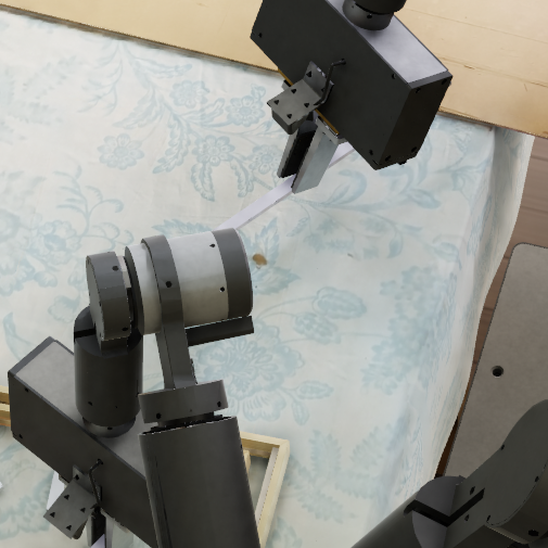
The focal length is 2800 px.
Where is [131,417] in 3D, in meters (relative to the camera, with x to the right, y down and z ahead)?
(-0.097, 0.098, 1.920)

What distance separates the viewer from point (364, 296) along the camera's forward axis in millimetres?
2197

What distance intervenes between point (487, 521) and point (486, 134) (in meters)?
0.67

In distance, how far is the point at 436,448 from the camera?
7.536ft

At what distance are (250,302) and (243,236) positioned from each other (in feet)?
1.33

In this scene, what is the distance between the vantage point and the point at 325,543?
2.09 m

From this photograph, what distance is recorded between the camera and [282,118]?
2.07 m

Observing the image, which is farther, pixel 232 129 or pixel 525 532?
pixel 232 129

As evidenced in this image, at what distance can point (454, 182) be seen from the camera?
88.45 inches

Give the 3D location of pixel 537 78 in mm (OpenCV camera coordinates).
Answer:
(215, -160, 2289)

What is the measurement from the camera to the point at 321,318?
7.183 ft

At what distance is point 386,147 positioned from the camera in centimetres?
204.8

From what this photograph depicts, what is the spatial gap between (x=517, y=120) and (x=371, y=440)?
31.0cm

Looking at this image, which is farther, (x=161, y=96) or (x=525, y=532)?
(x=161, y=96)

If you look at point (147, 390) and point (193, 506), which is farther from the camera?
point (147, 390)

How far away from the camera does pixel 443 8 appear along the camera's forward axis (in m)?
2.33

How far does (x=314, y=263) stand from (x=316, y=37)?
0.22 meters
